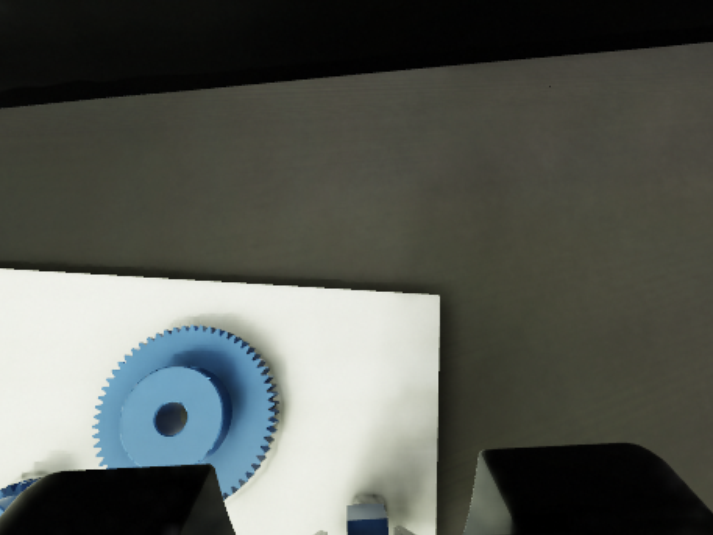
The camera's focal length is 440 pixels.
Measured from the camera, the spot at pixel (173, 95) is 207 millimetres away.
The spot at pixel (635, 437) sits 166 millimetres from the camera.
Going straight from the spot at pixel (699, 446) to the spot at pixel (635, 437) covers 24 millimetres.
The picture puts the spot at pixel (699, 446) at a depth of 164 millimetres.
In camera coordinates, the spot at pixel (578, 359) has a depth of 173 millimetres.
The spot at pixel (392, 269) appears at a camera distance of 184 millimetres.
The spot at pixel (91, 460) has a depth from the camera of 162 millimetres.
